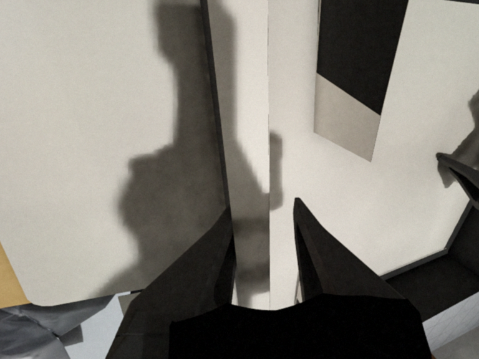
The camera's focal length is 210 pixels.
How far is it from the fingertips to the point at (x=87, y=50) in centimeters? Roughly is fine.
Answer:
12
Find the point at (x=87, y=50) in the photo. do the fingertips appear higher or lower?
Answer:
lower
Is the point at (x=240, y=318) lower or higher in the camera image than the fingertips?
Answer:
lower
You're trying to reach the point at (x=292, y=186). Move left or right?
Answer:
right
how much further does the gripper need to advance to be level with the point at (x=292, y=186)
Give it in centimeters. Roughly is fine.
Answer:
5
